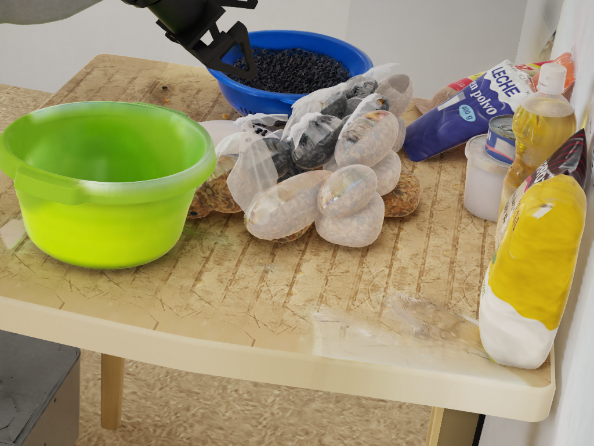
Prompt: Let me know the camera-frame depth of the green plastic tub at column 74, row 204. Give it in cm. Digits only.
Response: 130

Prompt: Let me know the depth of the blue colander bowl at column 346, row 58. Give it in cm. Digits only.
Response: 185

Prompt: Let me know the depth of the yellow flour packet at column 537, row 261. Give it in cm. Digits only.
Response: 123

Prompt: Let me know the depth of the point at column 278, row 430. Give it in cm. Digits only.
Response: 236

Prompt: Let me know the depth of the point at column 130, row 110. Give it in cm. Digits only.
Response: 152

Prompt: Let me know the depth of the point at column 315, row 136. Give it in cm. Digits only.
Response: 151

